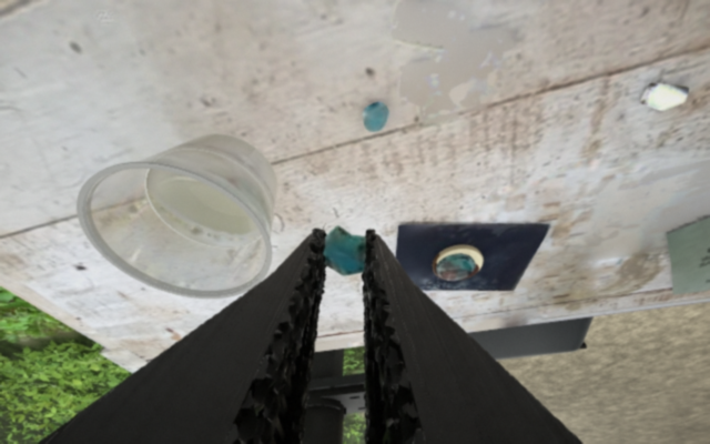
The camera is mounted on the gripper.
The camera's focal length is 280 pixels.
From the viewpoint of this photo, the white stone at <666, 93> is 15.1 centimeters away.
From where the picture was taken, the rough turquoise stone at <347, 248> is about 9.5 centimeters away.
The distance from the camera to the small teal blue stone at <377, 114> is 16.1 centimeters.
Looking through the camera, the dark multicolour oval stone at <450, 272> is about 22.9 centimeters away.
The depth of point <306, 343> is 7.9 centimeters.
Measured from the camera, point <526, 351> sits behind point <296, 270> by 60.4 centimeters.
